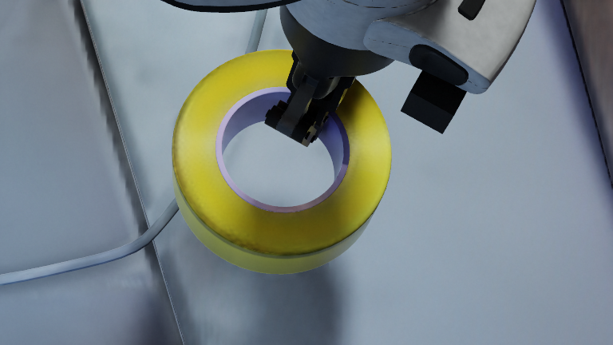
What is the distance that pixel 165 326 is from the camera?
31.15 inches

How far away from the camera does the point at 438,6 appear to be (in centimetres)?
54.7

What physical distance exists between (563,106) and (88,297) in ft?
1.264

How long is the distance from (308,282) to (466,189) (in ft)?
0.458

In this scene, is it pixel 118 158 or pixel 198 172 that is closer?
pixel 198 172

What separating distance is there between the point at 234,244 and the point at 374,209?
0.088m

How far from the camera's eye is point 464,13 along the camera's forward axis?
0.550 meters

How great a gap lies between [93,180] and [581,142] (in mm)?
367

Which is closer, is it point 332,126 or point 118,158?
point 332,126

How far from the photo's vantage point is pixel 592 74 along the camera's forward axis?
2.868 feet

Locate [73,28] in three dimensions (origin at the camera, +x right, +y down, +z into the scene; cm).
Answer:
(-17.7, -10.9, 86.2)

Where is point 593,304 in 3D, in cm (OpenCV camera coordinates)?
(20.7, 9.5, 81.9)

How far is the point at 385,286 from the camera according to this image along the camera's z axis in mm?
804

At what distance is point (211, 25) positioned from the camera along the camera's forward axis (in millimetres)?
859

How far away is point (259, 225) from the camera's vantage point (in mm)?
680

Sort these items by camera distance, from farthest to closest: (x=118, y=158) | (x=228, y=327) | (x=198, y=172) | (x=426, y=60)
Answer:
(x=118, y=158) → (x=228, y=327) → (x=198, y=172) → (x=426, y=60)

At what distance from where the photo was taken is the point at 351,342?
786mm
